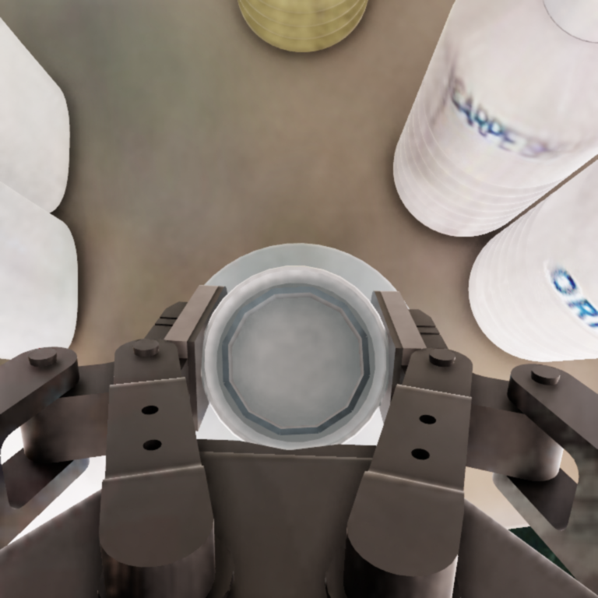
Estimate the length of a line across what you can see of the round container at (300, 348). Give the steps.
Physical size ≈ 3.3 cm
Edges: (262, 426), (328, 294)
Size in pixels = √((328 − 262)² + (426 − 294)²) = 148 px
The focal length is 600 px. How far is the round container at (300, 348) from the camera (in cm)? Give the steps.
Distance = focal length × physical size / size in pixels = 600 × 3.3 / 148 = 13.4 cm
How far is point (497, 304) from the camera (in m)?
0.32
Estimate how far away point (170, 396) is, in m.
0.09
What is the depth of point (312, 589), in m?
0.07
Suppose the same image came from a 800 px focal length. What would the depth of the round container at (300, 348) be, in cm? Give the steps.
Distance = focal length × physical size / size in pixels = 800 × 3.3 / 148 = 17.8 cm
